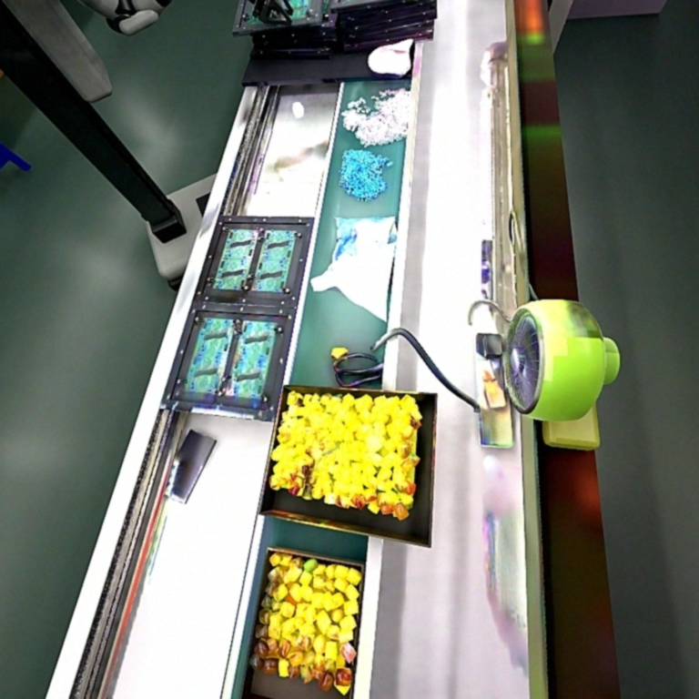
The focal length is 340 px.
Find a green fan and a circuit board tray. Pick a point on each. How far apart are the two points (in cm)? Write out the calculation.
Green fan: at (572, 349), depth ≈ 44.8 cm
Circuit board tray: at (230, 360), depth ≈ 77.0 cm
Difference across the image ≈ 55.9 cm
Depth difference = 77.0 - 44.8 = 32.2 cm
Straight-line distance = sqrt(difference across the image^2 + depth difference^2) = sqrt(55.9^2 + 32.2^2) = 64.5 cm
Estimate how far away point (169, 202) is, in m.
1.573
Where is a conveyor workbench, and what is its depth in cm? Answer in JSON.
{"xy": [216, 200], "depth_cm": 93.2}
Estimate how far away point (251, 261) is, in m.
0.857
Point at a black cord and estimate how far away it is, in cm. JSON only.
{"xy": [398, 329], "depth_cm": 68.9}
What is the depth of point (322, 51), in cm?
105.2
